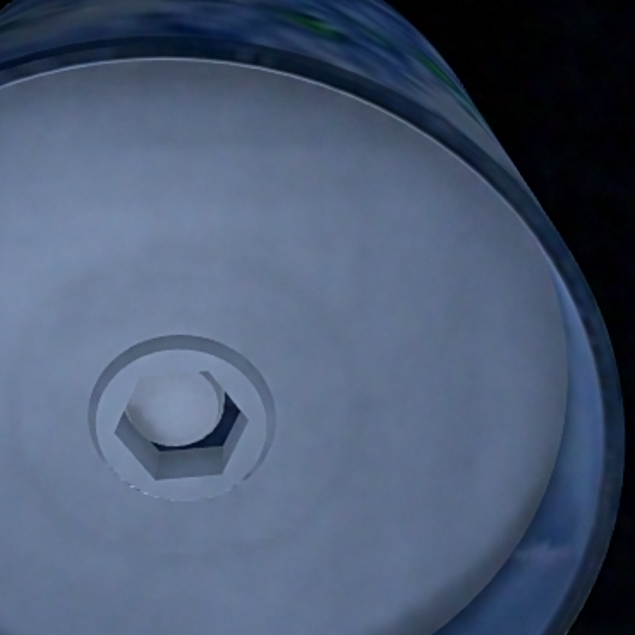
Quick one: depth of point [251, 472]?

14.1 centimetres

Range to point [532, 354]?

14.1 centimetres

Determine whether point [374, 297] is positioned at a distance of less than 6.7 centimetres from the camera.

no

distance point [170, 246] and point [532, 354]

4.1 centimetres

the camera and point [170, 246] less than 30 centimetres apart?

yes

